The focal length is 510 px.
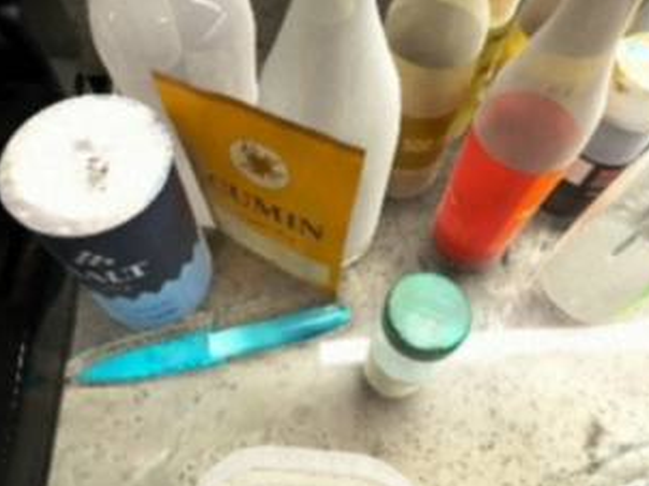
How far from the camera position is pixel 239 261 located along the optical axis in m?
0.381

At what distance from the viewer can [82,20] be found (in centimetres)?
44.0

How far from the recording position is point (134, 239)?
0.254 m

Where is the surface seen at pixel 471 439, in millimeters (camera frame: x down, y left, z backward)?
(124, -90, -329)

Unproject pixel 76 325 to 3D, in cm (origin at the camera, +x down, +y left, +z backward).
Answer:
(5.9, 17.8, -35.2)

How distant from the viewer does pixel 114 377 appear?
32.8cm

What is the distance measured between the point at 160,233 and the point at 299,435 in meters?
0.157

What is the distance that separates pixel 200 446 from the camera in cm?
31.9

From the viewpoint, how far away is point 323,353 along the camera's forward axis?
351 mm

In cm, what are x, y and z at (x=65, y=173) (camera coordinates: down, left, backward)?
(-3.5, 13.1, -24.7)

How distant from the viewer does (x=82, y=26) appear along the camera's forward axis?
17.53 inches

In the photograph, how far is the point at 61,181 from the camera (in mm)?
245

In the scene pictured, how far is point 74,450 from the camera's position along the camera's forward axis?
31.4 cm
